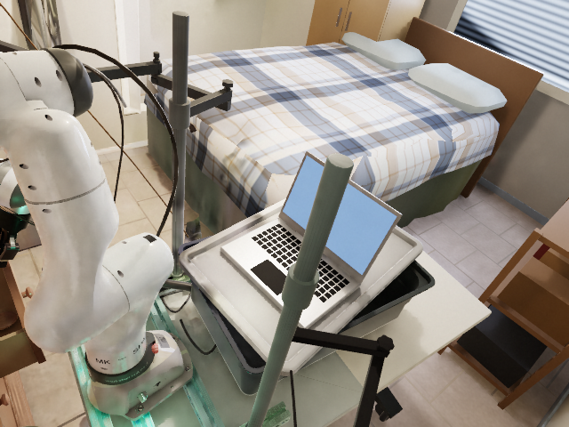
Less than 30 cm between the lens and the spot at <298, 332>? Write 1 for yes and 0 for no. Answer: 0
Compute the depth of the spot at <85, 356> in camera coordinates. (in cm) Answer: 77.6
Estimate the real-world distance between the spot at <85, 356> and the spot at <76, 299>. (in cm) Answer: 26.0
